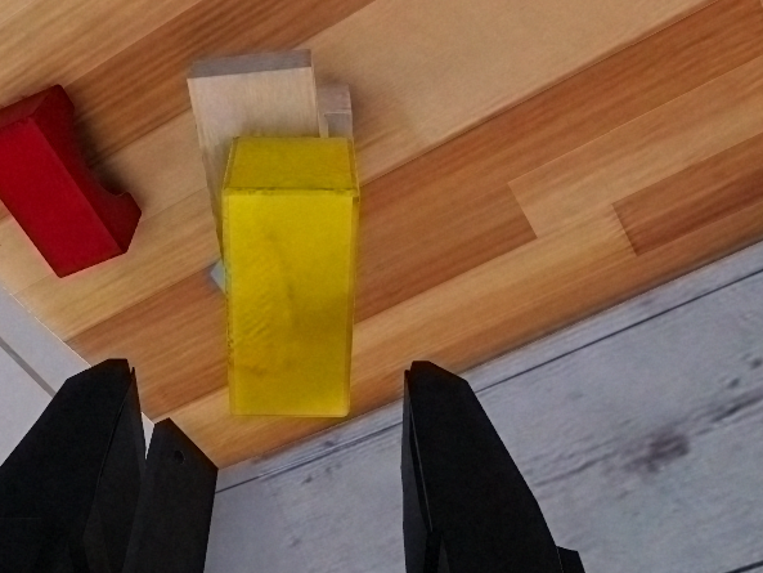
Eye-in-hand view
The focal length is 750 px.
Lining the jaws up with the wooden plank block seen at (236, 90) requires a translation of 0.4 in to the left and 1.6 in up.
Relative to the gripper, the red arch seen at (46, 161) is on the left.
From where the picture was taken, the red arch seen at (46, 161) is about 10.0 in away.
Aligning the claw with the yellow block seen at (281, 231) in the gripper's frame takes 0.0 in to the right and 0.8 in up.
